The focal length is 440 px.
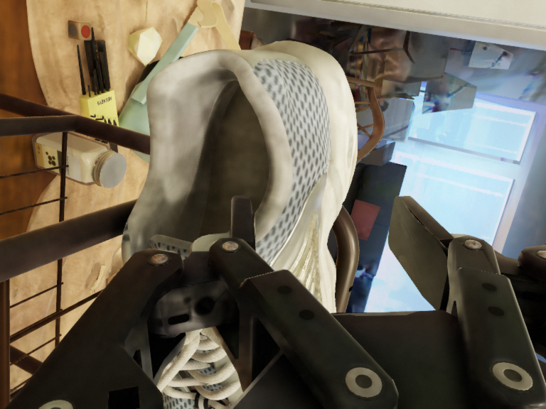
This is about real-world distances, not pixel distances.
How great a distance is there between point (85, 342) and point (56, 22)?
0.521 meters

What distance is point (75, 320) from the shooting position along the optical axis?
667 mm

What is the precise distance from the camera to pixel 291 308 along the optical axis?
88 millimetres

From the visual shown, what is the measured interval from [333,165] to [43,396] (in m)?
0.176

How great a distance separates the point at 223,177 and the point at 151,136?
60mm

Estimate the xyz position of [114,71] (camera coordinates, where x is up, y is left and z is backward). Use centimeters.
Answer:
(18.2, 21.7, -59.5)

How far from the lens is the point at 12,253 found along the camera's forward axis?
0.154 m

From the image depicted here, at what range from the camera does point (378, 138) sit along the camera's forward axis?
2.029 meters

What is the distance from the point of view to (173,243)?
0.581ft

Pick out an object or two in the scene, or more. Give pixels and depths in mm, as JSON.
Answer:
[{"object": "brown chair", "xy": [374, 135], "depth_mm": 2036}, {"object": "wire shoe rack", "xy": [87, 232], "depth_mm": 184}, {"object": "cream faceted block", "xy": [146, 45], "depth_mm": 603}, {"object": "wooden die", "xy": [82, 29], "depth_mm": 510}]

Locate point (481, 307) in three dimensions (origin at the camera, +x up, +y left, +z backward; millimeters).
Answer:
(-21, -43, -90)

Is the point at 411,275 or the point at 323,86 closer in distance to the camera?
the point at 411,275

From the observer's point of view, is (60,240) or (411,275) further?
(60,240)

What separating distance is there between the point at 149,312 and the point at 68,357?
0.071 feet

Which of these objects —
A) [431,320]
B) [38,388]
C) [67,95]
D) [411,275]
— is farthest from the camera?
[67,95]

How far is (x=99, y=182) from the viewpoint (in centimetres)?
49.6

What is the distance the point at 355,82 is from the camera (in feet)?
6.516

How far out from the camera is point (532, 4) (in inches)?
54.41
